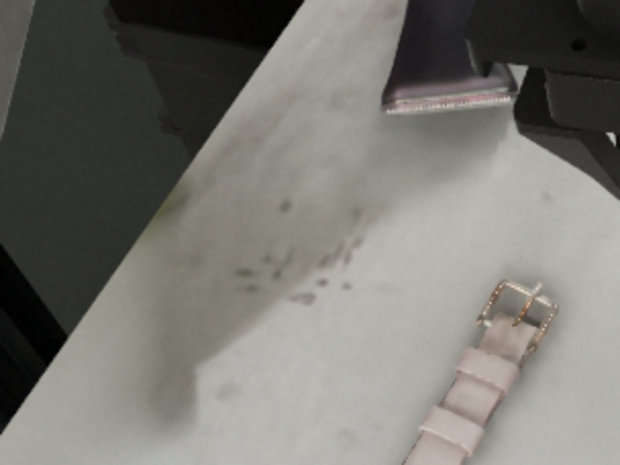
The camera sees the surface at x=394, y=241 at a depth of 0.52m.
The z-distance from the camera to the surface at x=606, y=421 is 0.44m.
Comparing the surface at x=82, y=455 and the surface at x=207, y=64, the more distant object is the surface at x=207, y=64.
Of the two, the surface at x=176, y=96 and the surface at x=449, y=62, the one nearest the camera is the surface at x=449, y=62.
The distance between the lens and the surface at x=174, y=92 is 1.42m.
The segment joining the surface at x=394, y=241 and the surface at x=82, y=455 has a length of 0.15m.
